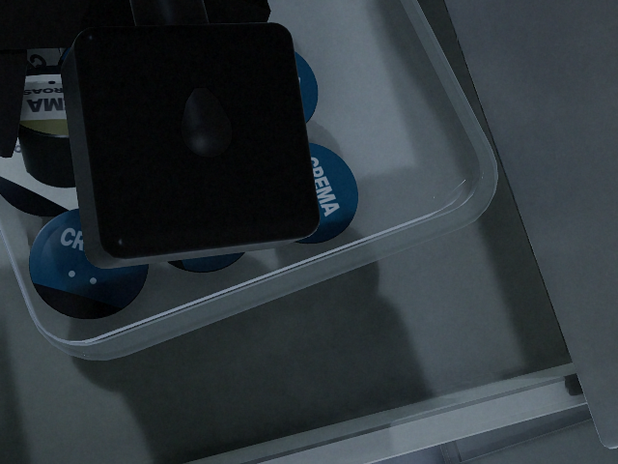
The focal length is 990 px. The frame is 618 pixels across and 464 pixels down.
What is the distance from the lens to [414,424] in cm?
23.1

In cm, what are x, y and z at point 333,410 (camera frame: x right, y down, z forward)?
(0.9, 6.5, 36.0)

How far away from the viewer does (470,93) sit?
417mm

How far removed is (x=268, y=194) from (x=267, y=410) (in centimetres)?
18.7

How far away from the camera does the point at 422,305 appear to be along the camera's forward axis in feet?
1.25

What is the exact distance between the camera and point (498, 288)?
0.39 meters

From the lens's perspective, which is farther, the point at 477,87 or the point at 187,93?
the point at 477,87

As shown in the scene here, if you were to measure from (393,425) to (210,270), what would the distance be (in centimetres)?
12.2

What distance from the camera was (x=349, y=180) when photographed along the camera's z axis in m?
0.36

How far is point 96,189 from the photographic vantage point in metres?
0.17

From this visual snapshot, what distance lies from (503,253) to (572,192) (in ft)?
0.61

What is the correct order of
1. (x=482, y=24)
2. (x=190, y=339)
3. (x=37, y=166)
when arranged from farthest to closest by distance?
(x=190, y=339) → (x=37, y=166) → (x=482, y=24)

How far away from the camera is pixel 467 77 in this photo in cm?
41.9

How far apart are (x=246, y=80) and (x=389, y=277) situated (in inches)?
8.19

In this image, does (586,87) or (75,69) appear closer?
(75,69)

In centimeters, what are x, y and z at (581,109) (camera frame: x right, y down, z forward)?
(5.5, -2.5, 20.1)

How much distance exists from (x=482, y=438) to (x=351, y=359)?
2.18 inches

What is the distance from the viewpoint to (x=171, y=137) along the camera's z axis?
0.18 meters

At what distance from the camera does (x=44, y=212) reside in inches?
13.18

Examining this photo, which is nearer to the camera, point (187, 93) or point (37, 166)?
point (187, 93)

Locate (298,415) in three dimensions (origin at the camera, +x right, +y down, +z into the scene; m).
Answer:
(-0.004, 0.066, 0.357)

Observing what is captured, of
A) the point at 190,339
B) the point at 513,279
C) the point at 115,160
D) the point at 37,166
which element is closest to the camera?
the point at 115,160

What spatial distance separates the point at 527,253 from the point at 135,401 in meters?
0.17
